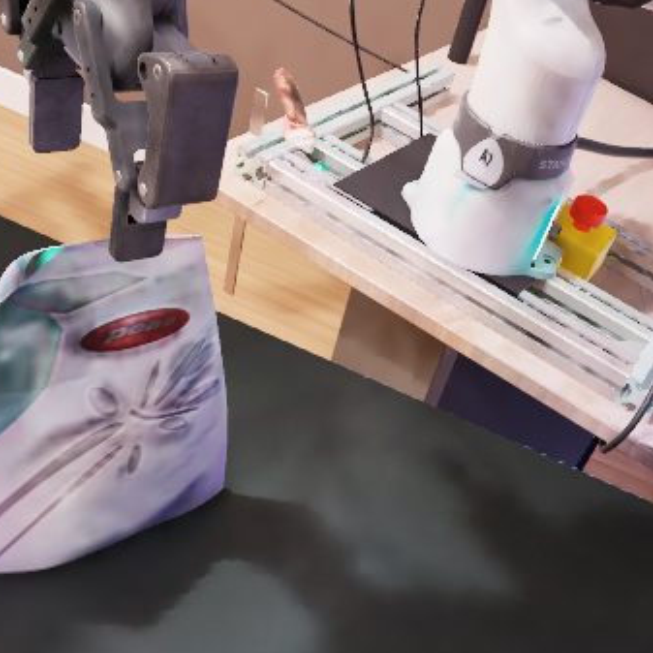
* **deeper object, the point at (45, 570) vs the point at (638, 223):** point at (638, 223)
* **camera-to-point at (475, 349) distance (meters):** 0.803
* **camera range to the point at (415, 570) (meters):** 0.582
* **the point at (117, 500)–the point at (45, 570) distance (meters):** 0.060
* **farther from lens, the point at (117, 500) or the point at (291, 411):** point at (291, 411)
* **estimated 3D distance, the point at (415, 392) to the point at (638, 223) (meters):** 0.399
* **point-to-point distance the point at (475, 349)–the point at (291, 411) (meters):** 0.219
